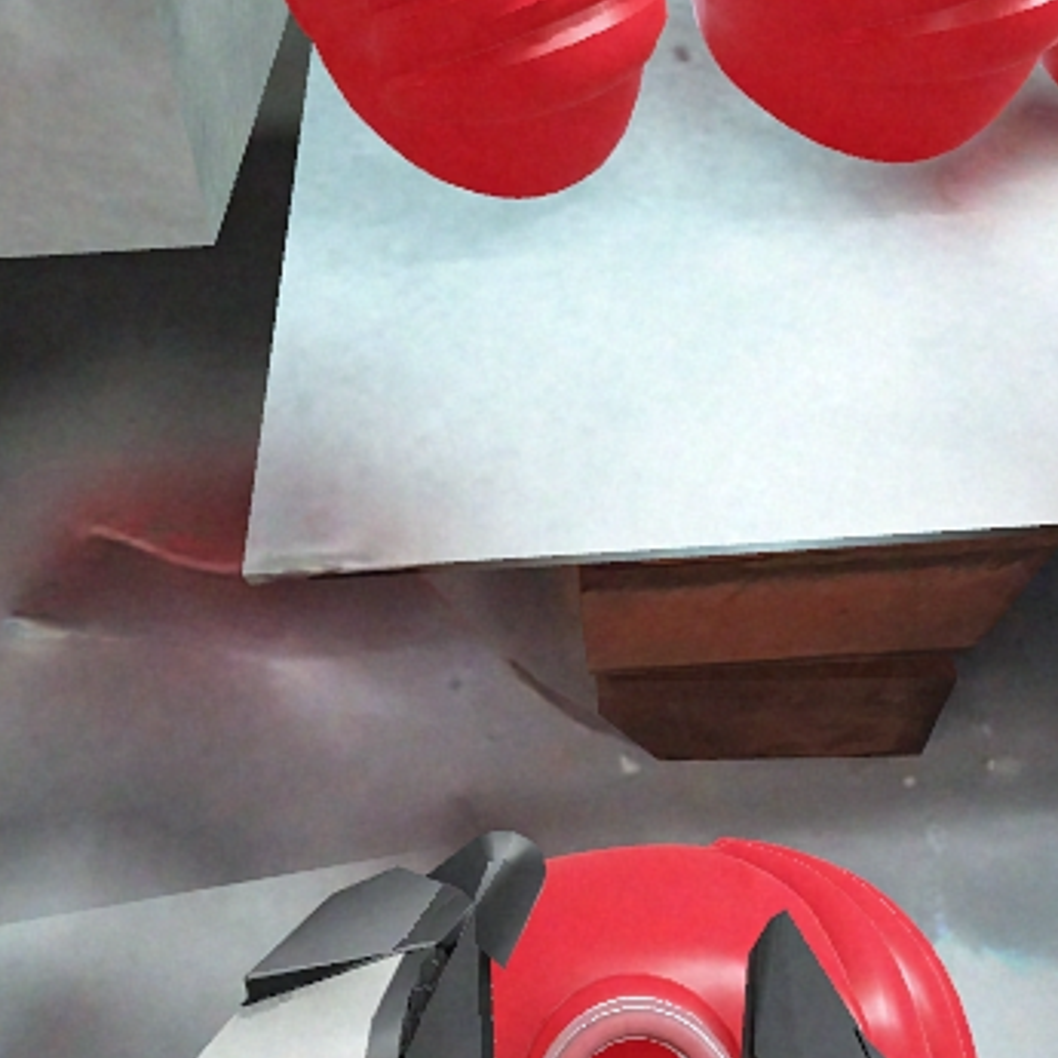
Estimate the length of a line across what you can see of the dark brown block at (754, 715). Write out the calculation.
Physical size ≈ 10.3 cm
Edge pixels: (612, 723), (943, 705)
Size in pixels = √((943 - 612)² + (723 - 705)²) = 331 px
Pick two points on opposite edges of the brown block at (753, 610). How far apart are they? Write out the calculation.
Physical size ≈ 11.8 cm
Edge pixels: (583, 621), (1020, 593)
Size in pixels = √((1020 - 583)² + (621 - 593)²) = 438 px
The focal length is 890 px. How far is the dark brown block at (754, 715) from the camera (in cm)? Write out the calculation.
Distance from the camera = focal length · physical size / size in pixels = 890 · 10.3 / 331 = 27.7 cm
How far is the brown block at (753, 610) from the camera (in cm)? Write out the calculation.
Distance from the camera = focal length · physical size / size in pixels = 890 · 11.8 / 438 = 24.0 cm
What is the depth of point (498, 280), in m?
0.256
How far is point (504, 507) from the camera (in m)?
0.217
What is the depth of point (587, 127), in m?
0.244
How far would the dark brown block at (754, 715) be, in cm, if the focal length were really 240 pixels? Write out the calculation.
Distance from the camera = focal length · physical size / size in pixels = 240 · 10.3 / 331 = 7.5 cm
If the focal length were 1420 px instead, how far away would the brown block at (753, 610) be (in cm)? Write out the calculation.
Distance from the camera = focal length · physical size / size in pixels = 1420 · 11.8 / 438 = 38.3 cm
